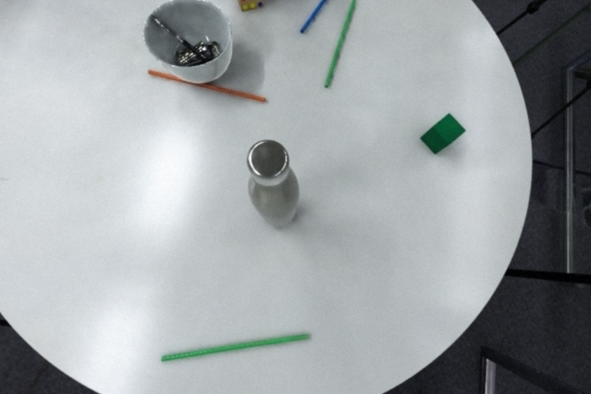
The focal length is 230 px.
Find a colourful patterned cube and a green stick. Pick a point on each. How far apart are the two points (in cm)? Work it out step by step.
Colourful patterned cube: at (250, 1), depth ~ 51.6 cm
Green stick: at (211, 351), depth ~ 39.3 cm
Difference in the image plane ~ 71.0 cm
Depth difference = 51.6 - 39.3 = 12.3 cm
Total distance = sqrt(difference in the image plane**2 + depth difference**2) = sqrt(71.0**2 + 12.3**2) = 72.1 cm
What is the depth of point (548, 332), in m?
1.179
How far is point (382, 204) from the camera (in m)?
0.471
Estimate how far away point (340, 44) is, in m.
0.525
